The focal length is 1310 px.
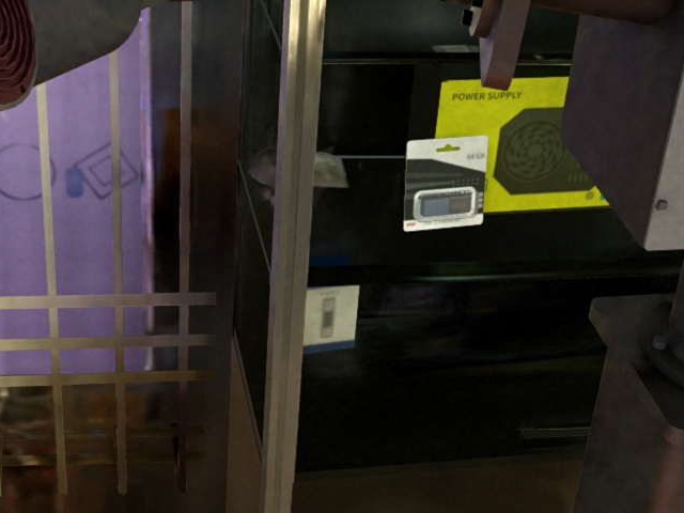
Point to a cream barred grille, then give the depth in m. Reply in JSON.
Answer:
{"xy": [34, 301], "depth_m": 1.800}

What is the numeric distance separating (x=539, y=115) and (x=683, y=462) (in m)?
0.656

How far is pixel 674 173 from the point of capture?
0.798 meters

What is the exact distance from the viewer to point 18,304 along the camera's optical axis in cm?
179.9

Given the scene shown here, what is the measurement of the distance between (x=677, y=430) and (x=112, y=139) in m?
0.996

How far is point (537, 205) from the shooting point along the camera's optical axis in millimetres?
1591

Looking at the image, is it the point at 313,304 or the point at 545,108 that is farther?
the point at 313,304

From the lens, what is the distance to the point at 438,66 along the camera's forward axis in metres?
1.501

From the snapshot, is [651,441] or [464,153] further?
[464,153]

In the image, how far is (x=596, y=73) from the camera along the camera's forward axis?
2.901ft

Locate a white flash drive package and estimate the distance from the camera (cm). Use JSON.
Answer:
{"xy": [461, 190], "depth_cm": 153.0}

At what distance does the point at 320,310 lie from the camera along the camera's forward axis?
1.718 metres

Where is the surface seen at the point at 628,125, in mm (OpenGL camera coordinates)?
(184, 84, -838)

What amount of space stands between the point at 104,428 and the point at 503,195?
0.843 metres

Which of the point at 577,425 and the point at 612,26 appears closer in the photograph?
the point at 612,26

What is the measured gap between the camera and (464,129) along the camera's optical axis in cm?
151.0

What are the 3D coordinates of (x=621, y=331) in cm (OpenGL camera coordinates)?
(21.6, -5.8, -101.0)

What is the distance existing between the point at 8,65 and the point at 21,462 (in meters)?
1.580

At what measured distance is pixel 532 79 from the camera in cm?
149.6
